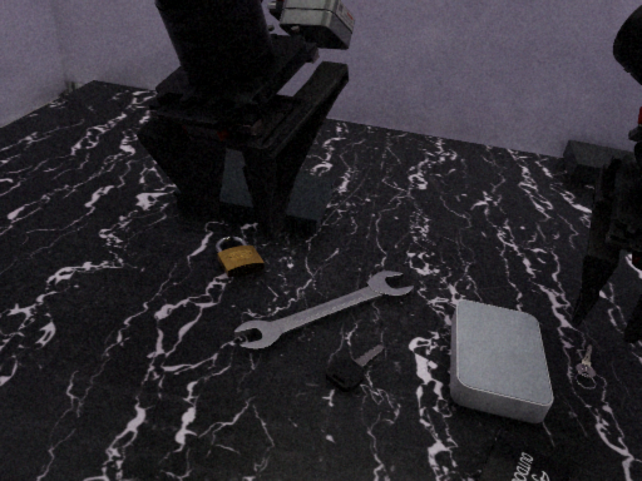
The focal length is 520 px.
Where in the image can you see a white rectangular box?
[490, 350]

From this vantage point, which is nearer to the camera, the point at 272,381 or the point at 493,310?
the point at 272,381

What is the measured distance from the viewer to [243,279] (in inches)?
19.31

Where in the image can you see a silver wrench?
(374,288)

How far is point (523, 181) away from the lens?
746 millimetres

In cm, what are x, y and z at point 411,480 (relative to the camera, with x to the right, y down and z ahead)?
(5.9, 15.5, 33.8)

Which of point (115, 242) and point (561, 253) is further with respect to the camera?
point (561, 253)

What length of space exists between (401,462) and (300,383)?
92 millimetres

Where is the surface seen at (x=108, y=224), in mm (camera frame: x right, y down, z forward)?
(-220, -16, 542)

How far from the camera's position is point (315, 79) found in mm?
342

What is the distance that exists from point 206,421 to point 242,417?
0.03 metres

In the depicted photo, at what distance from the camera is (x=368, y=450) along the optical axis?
0.35m

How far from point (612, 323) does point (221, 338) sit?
363 mm

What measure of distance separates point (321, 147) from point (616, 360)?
47.1 centimetres

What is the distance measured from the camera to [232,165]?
63.3 cm

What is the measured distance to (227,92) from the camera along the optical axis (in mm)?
303

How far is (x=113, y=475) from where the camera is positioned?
0.32m

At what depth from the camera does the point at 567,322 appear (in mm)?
490

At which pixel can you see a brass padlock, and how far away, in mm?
(230, 261), 493 mm

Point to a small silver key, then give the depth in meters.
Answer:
(584,365), 0.441 meters

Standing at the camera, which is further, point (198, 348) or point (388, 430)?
point (198, 348)
